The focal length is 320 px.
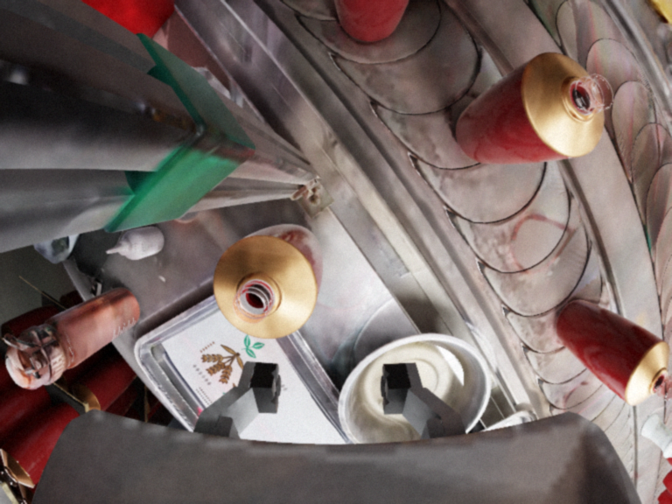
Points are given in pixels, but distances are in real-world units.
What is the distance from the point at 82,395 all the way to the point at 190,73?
0.629 meters

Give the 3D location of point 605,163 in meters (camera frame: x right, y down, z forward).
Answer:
(0.368, -0.121, 0.316)

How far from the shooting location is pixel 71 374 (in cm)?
44.7

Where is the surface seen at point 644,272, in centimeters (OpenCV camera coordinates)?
(49.3, 3.3, 34.1)

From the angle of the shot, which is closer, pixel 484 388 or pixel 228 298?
pixel 228 298

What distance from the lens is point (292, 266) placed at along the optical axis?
21.6cm

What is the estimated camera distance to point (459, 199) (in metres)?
0.348

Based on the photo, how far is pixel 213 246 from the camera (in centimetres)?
39.1

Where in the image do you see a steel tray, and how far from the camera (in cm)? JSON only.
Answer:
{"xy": [180, 404], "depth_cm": 42.1}

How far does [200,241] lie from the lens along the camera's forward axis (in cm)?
39.0

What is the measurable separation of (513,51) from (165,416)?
82.6 cm

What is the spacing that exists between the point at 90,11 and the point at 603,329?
45.3cm

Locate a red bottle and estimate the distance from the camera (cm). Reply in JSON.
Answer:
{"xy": [594, 334], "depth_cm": 28.0}

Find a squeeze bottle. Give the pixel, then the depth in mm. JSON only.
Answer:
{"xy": [141, 241], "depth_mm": 333}

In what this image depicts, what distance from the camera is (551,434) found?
3.10 inches

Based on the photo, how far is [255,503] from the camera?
0.066 meters

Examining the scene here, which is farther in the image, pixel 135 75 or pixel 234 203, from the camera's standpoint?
pixel 234 203

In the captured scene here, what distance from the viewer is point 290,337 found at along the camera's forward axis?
40.4 cm

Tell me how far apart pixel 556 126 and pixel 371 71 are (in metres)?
0.229

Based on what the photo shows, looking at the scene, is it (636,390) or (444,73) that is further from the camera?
(444,73)
